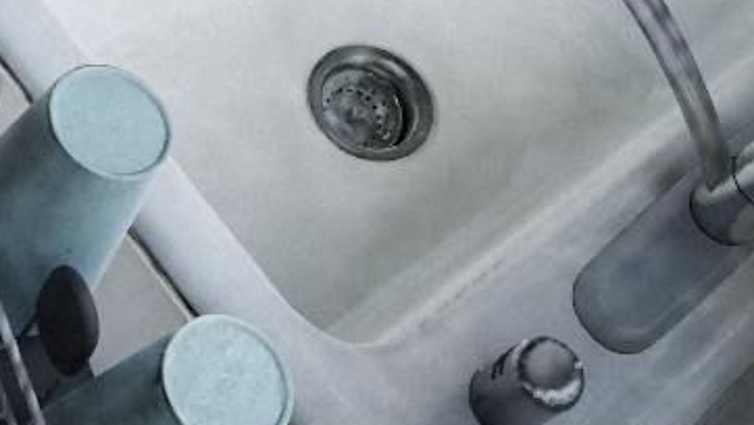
Input: What's the minimum gripper opening that fits around the short metallic cylinder?
Output: About 4.2 cm.
Input: How much is the distance from the faucet at [682, 267] to the short metallic cylinder at [494, 398]?
Output: About 16.8 cm.
